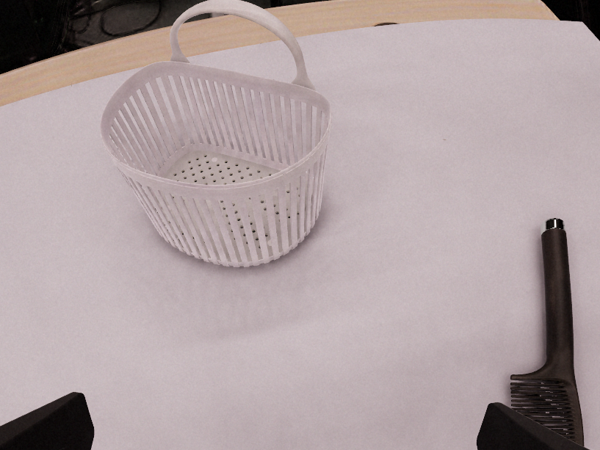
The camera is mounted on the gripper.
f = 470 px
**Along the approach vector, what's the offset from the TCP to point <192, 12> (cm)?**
19 cm

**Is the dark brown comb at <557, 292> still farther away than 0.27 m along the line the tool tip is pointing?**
no

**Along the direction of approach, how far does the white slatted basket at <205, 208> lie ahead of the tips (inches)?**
6 in

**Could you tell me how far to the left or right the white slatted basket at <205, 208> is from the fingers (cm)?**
left 5 cm

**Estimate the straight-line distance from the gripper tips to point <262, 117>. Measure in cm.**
23 cm

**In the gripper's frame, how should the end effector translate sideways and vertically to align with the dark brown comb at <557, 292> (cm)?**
right 17 cm / down 5 cm

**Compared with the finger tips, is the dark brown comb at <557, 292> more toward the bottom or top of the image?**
top

